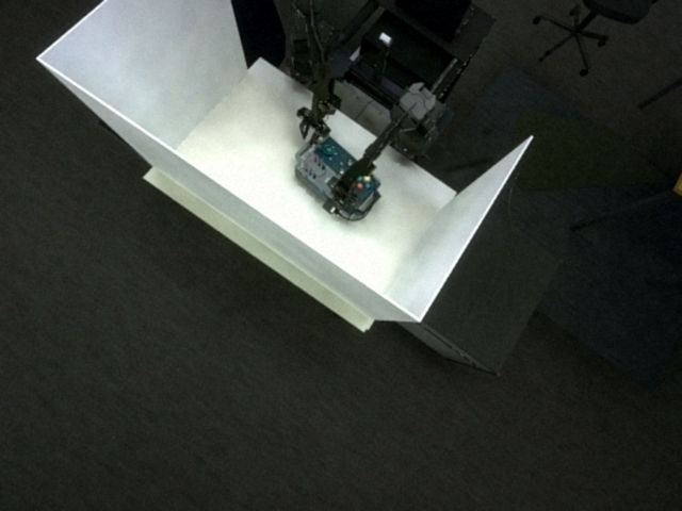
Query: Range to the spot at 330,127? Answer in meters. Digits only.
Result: 1.47
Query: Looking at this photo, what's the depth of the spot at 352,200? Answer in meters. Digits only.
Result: 1.20
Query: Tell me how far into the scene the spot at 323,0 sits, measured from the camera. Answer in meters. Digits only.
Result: 0.99
